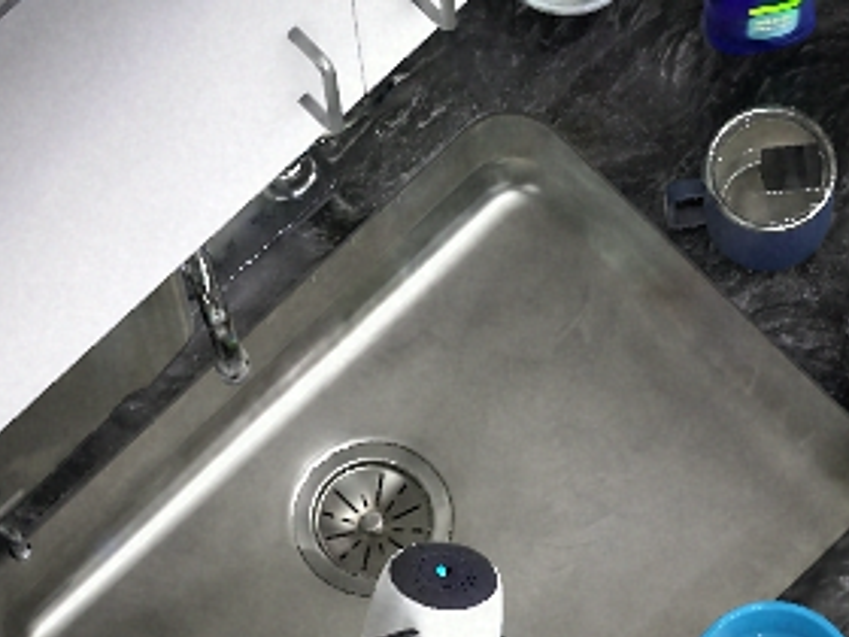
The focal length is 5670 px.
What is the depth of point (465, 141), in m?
4.030
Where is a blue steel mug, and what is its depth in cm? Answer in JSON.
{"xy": [729, 241], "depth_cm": 393.4}
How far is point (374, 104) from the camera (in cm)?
391.6
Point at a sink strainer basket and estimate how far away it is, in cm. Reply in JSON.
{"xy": [386, 517], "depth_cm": 410.2}
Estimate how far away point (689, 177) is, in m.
3.991
